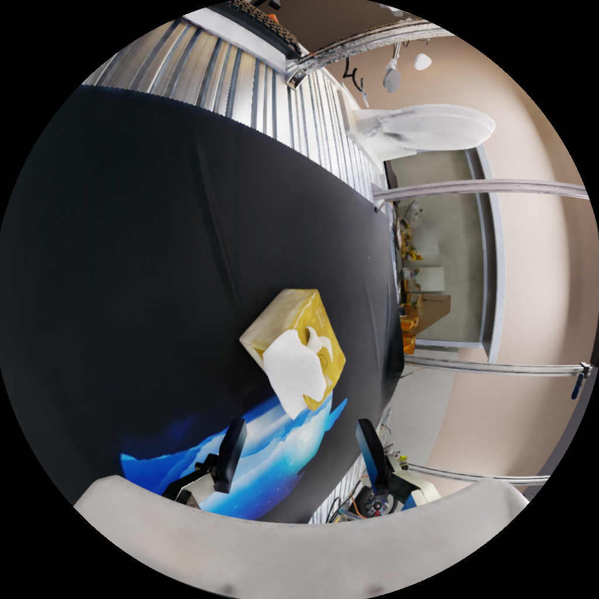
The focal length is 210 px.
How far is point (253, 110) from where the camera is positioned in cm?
20.7

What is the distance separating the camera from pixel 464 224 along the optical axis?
124.7cm

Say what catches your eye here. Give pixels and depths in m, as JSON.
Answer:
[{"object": "white sheet", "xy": [285, 368], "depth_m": 0.180}]

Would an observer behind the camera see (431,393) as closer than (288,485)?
No

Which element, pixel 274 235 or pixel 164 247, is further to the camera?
pixel 274 235

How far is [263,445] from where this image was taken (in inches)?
9.17

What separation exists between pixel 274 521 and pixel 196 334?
405 millimetres

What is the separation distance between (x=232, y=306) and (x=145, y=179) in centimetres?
14.4

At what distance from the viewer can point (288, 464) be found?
275 millimetres

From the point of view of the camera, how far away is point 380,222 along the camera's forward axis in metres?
0.613

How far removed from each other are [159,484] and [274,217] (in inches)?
12.84

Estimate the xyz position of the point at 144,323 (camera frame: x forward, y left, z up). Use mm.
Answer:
(132, 120, -18)

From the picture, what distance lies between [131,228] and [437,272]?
5.675 feet

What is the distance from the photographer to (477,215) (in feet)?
3.794

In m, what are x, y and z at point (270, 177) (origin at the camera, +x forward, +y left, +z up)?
(0.233, 0.036, 0.153)

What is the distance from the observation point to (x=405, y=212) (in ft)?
4.865

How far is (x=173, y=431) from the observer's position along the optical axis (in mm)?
143

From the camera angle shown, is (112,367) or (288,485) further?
(288,485)
